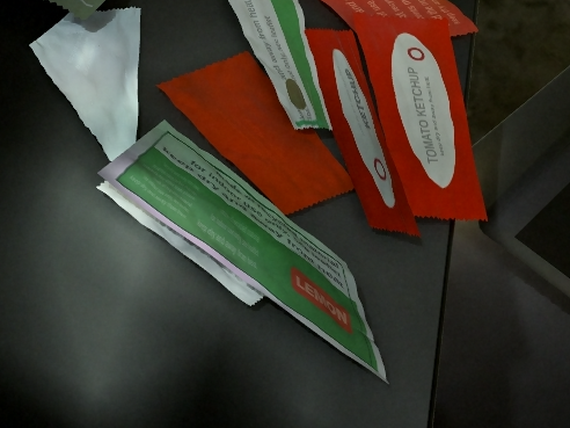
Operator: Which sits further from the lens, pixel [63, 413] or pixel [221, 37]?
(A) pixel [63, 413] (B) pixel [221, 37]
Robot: (B) pixel [221, 37]
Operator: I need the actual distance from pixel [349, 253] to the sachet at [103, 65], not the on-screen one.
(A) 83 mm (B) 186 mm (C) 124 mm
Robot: (A) 83 mm
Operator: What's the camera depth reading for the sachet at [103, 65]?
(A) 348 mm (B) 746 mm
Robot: (A) 348 mm
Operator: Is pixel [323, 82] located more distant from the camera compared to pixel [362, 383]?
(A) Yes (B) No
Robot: (A) Yes
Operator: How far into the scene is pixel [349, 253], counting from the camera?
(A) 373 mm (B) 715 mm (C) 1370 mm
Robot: (A) 373 mm
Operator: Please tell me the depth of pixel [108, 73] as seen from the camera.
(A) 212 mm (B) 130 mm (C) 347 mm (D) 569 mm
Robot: (C) 347 mm
